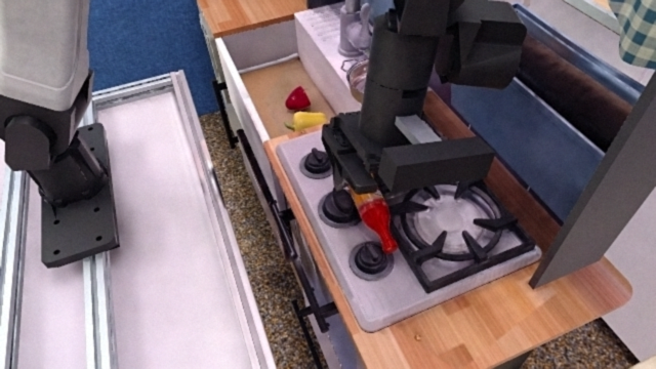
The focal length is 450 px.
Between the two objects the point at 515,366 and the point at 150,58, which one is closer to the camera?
the point at 515,366

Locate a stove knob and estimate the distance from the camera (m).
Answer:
[368, 258], 0.475 m

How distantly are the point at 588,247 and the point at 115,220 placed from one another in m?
0.49

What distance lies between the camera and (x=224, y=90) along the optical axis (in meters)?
1.07

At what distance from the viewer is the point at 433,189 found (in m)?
0.53

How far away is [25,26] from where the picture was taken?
338 millimetres

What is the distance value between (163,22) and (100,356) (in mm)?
1037

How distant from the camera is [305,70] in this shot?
928 millimetres

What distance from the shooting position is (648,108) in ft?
0.96

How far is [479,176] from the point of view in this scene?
0.38 m

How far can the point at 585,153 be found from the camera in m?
0.40

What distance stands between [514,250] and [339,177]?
7.87 inches

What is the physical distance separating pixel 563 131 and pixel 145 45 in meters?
1.14

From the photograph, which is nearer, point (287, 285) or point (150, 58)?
point (287, 285)

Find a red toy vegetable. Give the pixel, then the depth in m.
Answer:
(296, 99), 0.810 m

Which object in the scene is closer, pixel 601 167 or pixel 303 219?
pixel 601 167

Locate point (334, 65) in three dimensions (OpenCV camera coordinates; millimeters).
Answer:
(11, -200, 757)

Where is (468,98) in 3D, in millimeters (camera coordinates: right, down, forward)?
(172, -104, 551)

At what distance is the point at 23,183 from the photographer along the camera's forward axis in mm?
533
